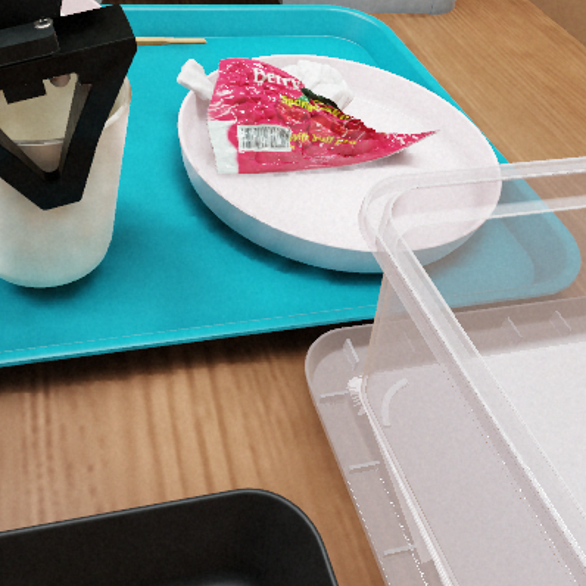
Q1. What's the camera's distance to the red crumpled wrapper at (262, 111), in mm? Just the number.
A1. 369

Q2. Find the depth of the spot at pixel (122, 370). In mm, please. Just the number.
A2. 286

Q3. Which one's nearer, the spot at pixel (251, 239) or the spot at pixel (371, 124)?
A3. spot at pixel (251, 239)

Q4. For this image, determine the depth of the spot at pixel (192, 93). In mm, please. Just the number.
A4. 386

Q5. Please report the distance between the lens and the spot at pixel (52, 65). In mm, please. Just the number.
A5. 176

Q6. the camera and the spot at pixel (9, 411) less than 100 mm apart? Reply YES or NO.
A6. NO

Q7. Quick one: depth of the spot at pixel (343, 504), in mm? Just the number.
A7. 269

